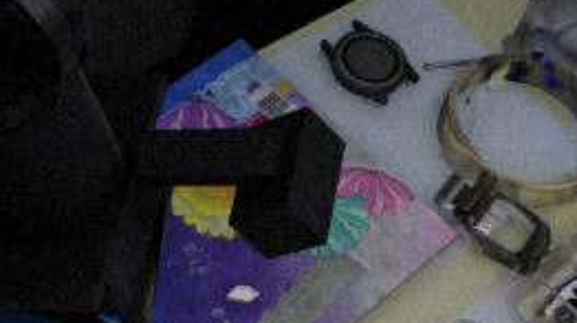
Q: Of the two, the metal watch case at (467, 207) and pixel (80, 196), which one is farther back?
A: the metal watch case at (467, 207)
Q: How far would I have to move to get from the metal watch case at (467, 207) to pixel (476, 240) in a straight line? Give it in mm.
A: 18 millimetres
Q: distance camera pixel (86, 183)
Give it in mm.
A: 402 millimetres
